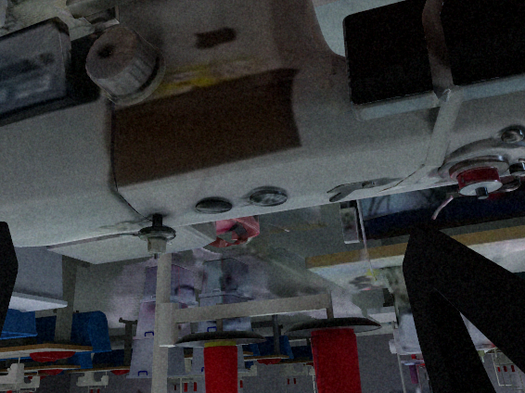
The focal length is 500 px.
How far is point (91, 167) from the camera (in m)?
0.32
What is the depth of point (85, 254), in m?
0.43
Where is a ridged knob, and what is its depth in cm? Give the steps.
Pixel: (130, 75)
Edges: (97, 39), (148, 87)
Span in the image = √((148 - 97)² + (87 - 39)²) = 70 px
Real span ≈ 4.5 cm
Distance from the camera = focal length · real span / span in the image = 500 · 4.5 / 70 = 32.1 cm
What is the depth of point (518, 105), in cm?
24.6
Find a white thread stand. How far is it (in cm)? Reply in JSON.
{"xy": [169, 319], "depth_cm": 62.0}
